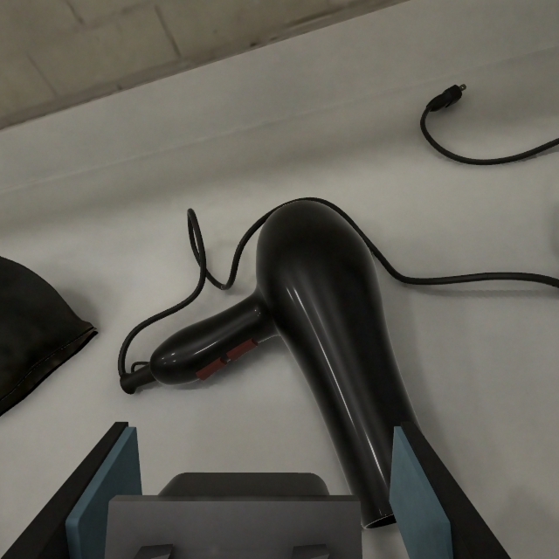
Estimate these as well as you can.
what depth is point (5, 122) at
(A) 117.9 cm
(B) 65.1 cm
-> B
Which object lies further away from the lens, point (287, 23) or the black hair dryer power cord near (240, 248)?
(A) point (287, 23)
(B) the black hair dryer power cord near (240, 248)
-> A
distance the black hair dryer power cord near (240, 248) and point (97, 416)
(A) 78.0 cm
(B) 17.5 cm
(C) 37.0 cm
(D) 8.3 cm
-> B
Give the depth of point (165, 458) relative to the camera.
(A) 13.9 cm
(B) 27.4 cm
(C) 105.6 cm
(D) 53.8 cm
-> B
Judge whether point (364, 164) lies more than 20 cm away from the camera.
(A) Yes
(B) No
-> A
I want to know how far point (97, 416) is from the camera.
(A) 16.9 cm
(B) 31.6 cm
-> B
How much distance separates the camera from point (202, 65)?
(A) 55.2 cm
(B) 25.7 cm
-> A
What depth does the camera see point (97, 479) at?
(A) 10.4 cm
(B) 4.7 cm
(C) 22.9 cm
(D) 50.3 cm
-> A
